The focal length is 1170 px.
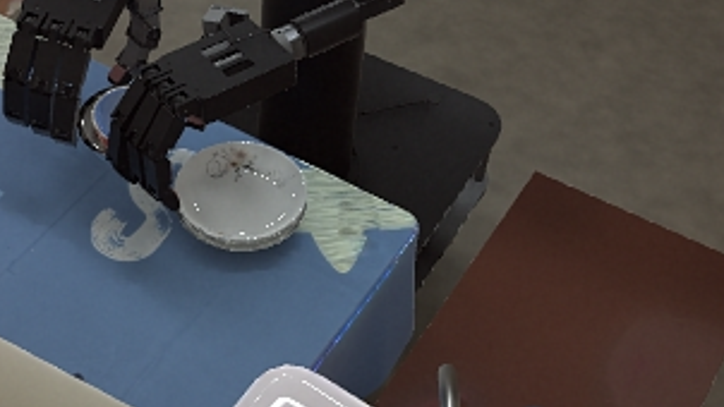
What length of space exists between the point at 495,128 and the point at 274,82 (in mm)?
903

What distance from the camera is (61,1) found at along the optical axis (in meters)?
1.443

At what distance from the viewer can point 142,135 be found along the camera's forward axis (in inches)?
53.64

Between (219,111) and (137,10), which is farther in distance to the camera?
(137,10)

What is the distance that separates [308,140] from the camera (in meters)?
1.939

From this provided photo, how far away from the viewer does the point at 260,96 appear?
138.9 centimetres

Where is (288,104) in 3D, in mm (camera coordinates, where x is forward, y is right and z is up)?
(1888, -119, 160)

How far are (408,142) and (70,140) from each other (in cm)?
85.7

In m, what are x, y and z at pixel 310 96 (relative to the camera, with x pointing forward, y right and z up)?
(1.869, -0.083, 0.170)

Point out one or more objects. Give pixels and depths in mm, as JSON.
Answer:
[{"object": "white plate", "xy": [250, 187], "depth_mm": 1549}]

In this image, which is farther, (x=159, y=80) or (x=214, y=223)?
(x=214, y=223)

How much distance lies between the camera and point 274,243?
1483 millimetres

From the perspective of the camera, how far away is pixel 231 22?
1.464 meters

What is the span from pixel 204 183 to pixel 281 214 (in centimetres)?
11.4

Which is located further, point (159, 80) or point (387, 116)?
point (387, 116)

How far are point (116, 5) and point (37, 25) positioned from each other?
108 millimetres

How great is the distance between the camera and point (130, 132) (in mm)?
1379

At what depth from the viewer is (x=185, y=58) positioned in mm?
1396
